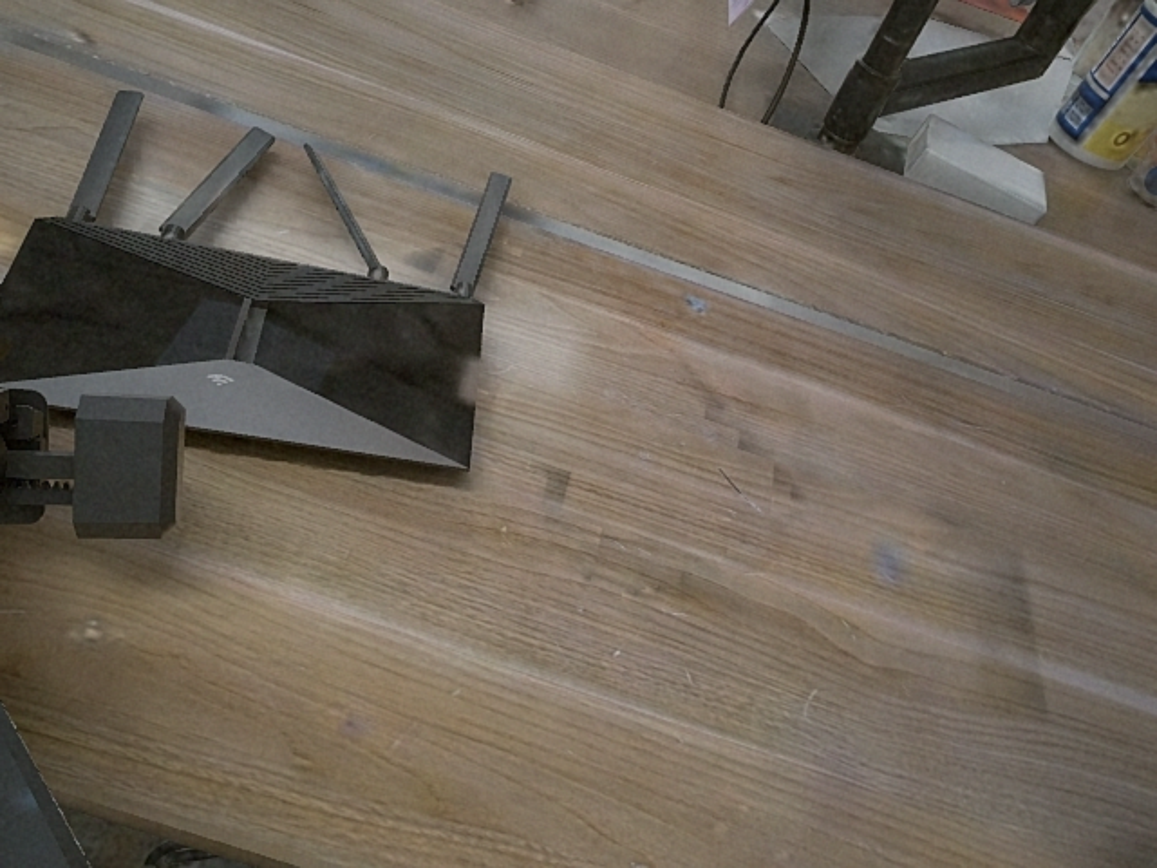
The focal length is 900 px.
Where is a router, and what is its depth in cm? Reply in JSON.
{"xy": [62, 281], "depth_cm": 49.1}
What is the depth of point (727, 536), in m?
0.54
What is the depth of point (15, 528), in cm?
43.1
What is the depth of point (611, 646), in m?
0.48
